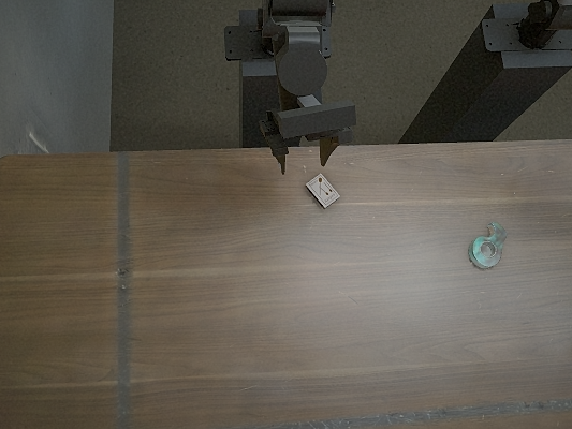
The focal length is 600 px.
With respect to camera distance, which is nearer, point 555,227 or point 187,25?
point 555,227

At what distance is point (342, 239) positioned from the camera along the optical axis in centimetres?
104.1

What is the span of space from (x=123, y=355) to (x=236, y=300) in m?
0.200

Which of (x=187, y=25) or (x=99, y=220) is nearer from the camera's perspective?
(x=99, y=220)

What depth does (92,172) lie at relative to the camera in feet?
3.407

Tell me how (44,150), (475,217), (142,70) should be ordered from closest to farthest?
(475,217), (44,150), (142,70)

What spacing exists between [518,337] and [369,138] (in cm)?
112.3

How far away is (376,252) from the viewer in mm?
1039

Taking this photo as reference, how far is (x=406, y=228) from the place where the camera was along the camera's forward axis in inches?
41.50

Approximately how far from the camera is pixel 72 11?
155.5cm

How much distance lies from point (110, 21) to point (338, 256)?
4.612 ft

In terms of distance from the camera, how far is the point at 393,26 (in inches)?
84.85

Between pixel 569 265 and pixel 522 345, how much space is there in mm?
171

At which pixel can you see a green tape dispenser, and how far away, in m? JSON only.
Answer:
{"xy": [490, 254], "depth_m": 1.050}

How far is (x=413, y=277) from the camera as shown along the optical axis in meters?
1.033

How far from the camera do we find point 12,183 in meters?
1.023

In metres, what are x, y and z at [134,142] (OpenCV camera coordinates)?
(-0.498, -0.239, 1.971)

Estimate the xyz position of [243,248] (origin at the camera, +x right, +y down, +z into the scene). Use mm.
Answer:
(-73, 58, 1024)
